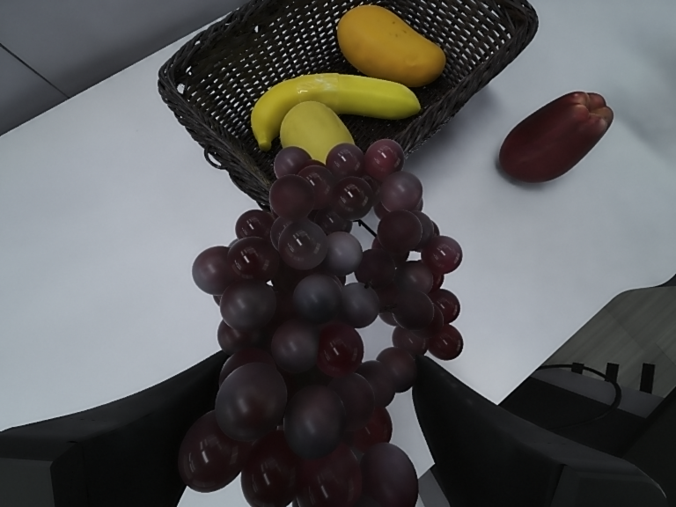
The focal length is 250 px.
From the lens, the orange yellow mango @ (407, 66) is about 26.1 centimeters away.
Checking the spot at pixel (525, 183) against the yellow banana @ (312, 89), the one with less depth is the yellow banana @ (312, 89).
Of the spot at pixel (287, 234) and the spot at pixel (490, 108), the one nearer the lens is the spot at pixel (287, 234).
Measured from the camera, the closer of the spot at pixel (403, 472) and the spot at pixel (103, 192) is the spot at pixel (403, 472).
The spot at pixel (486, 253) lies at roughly 27.0 centimeters from the camera.
